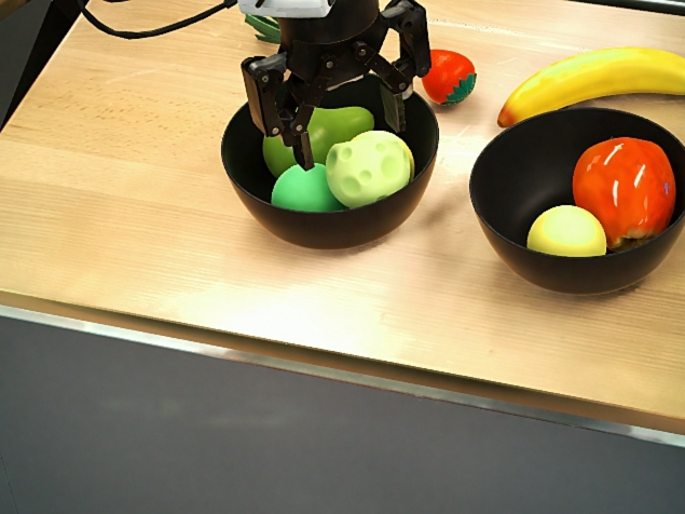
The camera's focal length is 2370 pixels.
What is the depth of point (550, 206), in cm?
185.8
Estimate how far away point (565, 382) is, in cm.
172.6
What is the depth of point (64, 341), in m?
1.862
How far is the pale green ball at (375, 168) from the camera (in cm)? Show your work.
Physical span ≈ 6.5 cm
Opposite edges: (326, 179), (409, 162)
Apparent span = √((409 - 326)² + (179 - 162)²) = 85 px
Distance from the camera = focal length × physical span / apparent span = 2370 × 6.5 / 85 = 181.2 cm
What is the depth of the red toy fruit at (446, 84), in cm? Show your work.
Physical span ≈ 4.4 cm
Opposite edges: (440, 104), (457, 53)
Apparent span = √((457 - 440)² + (104 - 53)²) = 54 px
Distance from the camera = focal length × physical span / apparent span = 2370 × 4.4 / 54 = 193.1 cm
